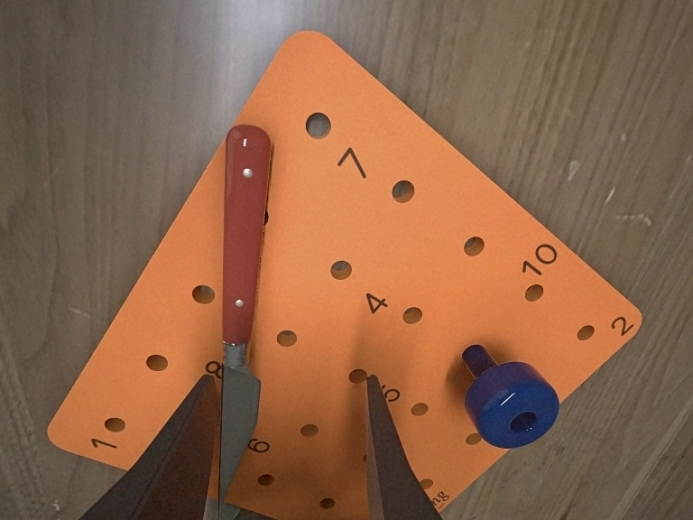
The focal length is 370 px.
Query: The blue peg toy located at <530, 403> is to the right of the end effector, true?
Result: Yep.
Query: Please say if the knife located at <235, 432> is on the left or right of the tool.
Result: Left.
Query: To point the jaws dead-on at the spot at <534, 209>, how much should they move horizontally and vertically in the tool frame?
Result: Right by 10 centimetres, up by 3 centimetres.
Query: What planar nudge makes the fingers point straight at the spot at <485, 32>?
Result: Right by 6 centimetres, up by 10 centimetres.
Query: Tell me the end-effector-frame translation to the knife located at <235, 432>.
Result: Left by 4 centimetres, down by 7 centimetres, forward by 5 centimetres.
